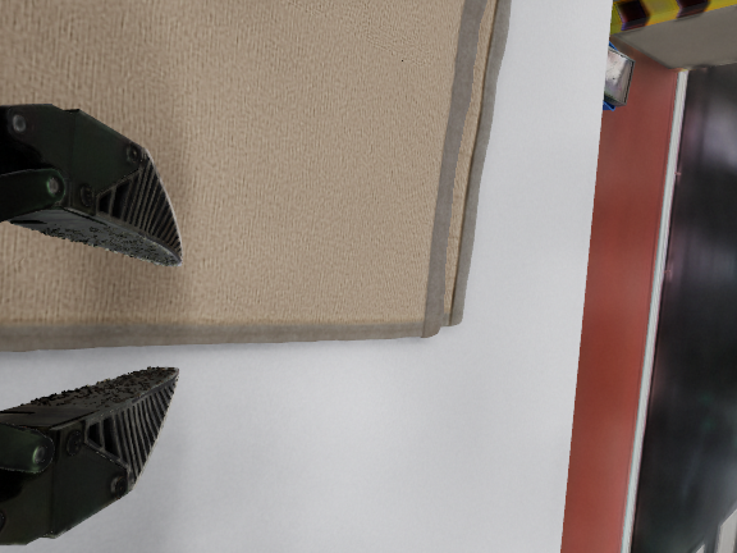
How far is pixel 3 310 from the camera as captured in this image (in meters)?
0.192

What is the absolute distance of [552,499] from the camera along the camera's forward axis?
0.514 metres

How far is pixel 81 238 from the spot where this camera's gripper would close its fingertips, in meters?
0.051

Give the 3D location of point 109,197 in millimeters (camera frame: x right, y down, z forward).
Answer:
(-70, -21, 137)

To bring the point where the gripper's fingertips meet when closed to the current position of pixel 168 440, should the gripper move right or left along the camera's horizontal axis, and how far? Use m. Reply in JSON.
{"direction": "left", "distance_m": 0.021}

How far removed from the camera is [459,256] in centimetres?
36.6

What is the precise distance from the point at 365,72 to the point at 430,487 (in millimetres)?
294

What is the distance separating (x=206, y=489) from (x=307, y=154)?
0.600 feet

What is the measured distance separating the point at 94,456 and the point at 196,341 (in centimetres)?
11.6

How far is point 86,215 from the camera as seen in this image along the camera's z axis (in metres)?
0.128

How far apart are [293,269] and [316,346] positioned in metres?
0.053

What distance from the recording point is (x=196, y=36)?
22.5 cm

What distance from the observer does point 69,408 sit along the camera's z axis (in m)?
0.135

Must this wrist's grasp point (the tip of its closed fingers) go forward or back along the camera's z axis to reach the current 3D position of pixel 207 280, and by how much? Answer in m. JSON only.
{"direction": "forward", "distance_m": 0.043}

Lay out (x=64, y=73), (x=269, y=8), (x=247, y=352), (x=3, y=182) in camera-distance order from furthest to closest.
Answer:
1. (x=247, y=352)
2. (x=269, y=8)
3. (x=64, y=73)
4. (x=3, y=182)

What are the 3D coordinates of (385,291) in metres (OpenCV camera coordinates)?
(0.011, 0.009, 0.321)

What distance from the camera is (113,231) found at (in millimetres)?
144

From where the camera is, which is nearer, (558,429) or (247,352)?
(247,352)

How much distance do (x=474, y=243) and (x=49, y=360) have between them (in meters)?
0.279

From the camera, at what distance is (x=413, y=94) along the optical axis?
314 millimetres

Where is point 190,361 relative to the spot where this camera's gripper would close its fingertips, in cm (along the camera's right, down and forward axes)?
(-1.1, 2.7, 5.3)

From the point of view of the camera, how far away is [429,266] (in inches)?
13.56

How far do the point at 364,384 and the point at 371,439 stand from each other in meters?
0.040

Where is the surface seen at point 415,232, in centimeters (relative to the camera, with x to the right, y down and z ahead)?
(3.0, -2.8, 33.1)

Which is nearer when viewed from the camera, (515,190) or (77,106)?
(77,106)

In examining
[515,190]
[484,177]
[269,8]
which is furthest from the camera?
[515,190]

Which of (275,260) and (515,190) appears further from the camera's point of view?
(515,190)
